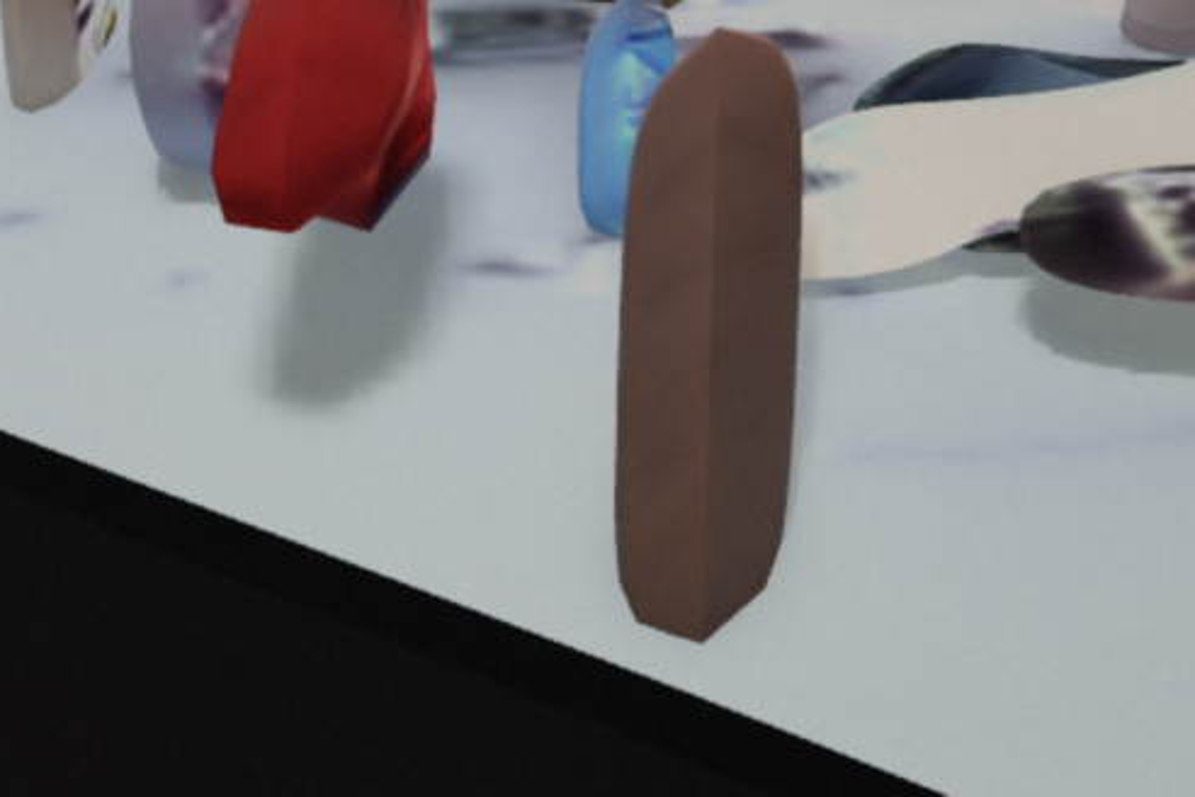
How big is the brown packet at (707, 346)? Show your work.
Actual size ≈ 17.8 cm
Edges: (695, 641), (720, 27)
Apparent size = sqrt((720 - 695)^2 + (641 - 27)^2) = 615 px
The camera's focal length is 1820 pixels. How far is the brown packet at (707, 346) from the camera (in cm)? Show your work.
Distance from the camera = focal length * actual size / apparent size = 1820 * 17.8 / 615 = 52.7 cm
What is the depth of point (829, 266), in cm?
59.7
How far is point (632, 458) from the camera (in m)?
0.487
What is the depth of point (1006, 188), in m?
0.621
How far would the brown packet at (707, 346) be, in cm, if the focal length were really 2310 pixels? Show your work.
Distance from the camera = focal length * actual size / apparent size = 2310 * 17.8 / 615 = 66.9 cm
